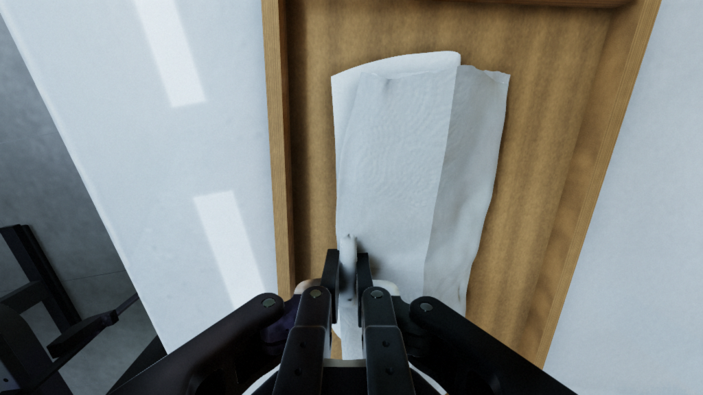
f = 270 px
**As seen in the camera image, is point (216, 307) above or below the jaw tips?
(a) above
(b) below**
b

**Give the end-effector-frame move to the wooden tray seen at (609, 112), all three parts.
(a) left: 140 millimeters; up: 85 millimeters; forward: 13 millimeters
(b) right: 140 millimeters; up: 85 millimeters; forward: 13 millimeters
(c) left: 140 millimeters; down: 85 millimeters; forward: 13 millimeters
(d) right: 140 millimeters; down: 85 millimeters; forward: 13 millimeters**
b

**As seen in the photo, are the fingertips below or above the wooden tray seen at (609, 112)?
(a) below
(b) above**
a

